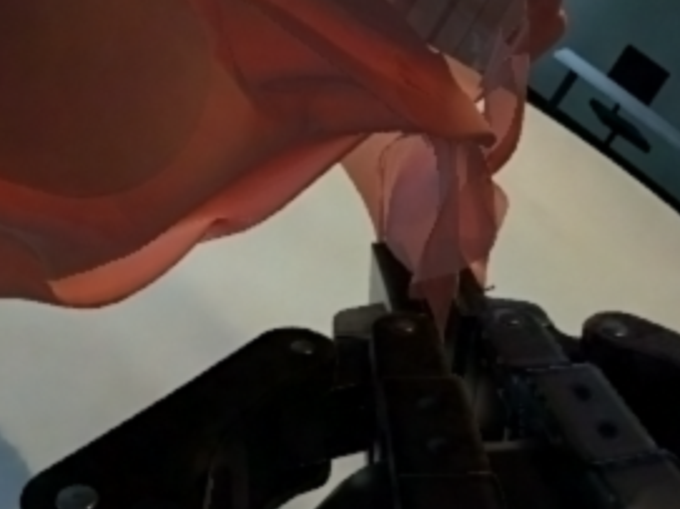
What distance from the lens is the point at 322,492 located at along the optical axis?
8.12 inches

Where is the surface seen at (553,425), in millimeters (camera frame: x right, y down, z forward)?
(29, 23, 97)

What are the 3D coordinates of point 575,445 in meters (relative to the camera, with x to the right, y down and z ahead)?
(0.030, 0.025, 0.091)

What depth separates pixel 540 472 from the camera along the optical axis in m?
0.095

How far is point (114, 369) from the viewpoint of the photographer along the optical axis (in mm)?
202

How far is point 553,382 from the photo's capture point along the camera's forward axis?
10.4cm

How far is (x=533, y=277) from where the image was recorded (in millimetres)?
404

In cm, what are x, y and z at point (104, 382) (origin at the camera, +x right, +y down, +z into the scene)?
(-6.4, 3.6, 19.7)

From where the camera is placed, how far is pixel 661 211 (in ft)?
2.285

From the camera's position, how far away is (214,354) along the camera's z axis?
22.9 cm

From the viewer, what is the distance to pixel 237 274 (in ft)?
0.883

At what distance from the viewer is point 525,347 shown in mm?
121

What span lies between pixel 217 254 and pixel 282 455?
0.159 meters
